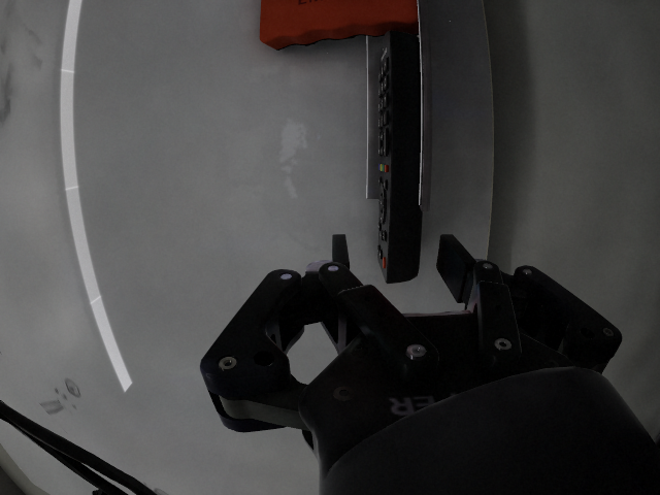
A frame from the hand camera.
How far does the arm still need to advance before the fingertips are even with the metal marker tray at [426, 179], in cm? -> 1.4
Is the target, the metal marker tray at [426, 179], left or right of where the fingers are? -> right
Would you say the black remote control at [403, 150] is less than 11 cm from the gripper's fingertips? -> yep
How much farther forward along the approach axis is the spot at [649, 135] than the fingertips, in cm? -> 10.0
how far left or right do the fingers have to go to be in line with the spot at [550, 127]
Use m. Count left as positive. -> -0.176
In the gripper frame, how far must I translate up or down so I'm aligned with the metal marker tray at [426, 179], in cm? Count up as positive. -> 3.6
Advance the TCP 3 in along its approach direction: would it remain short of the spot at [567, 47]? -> yep
